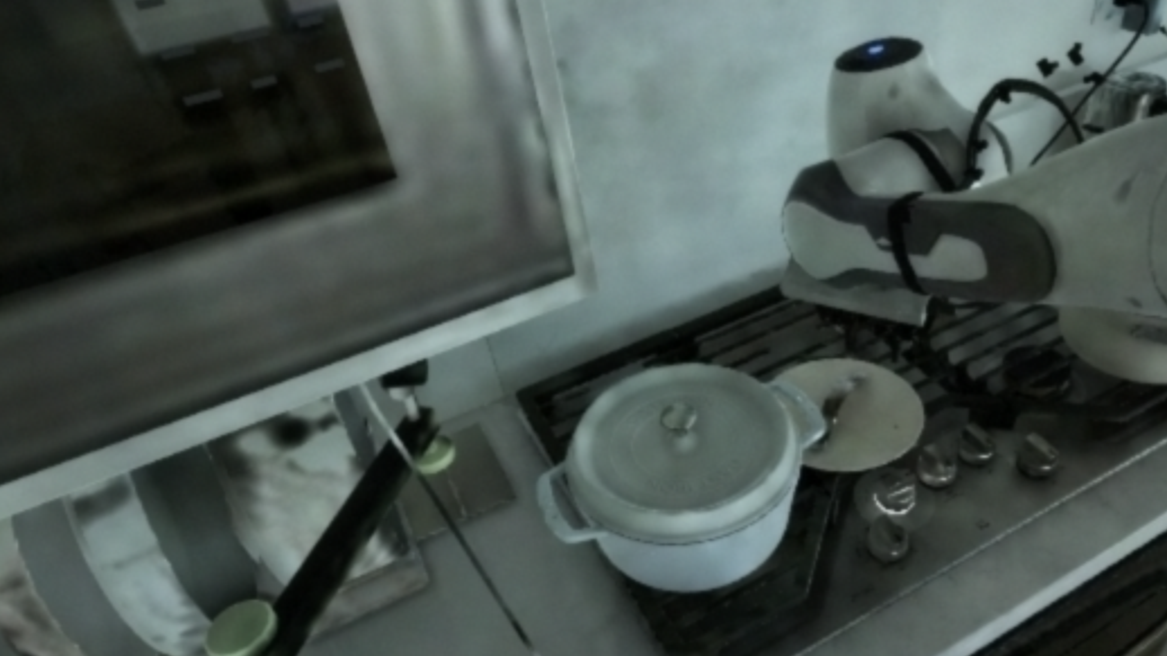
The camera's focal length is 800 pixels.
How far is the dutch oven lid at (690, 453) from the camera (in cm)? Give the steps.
Physical size ≈ 23.3 cm
Edges: (568, 453), (802, 453)
Apparent size = 802 − 568 = 234 px
Distance = focal length × physical size / apparent size = 800 × 23.3 / 234 = 79.7 cm
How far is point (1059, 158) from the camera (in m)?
0.439
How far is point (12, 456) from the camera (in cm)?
33.8
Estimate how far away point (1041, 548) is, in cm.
87.2
